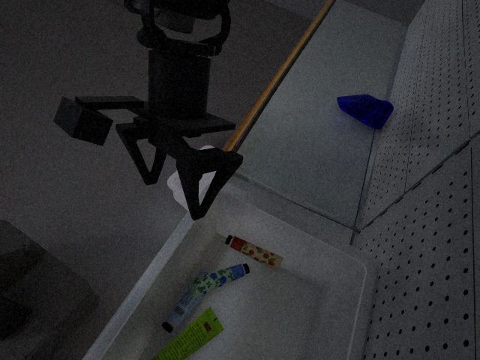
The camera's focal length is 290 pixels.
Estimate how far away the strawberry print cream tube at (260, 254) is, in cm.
57.5
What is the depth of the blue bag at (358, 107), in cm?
82.3
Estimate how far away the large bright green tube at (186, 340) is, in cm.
49.2
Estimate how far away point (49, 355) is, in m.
1.167
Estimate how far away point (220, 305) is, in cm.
52.5
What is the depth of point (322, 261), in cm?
52.5
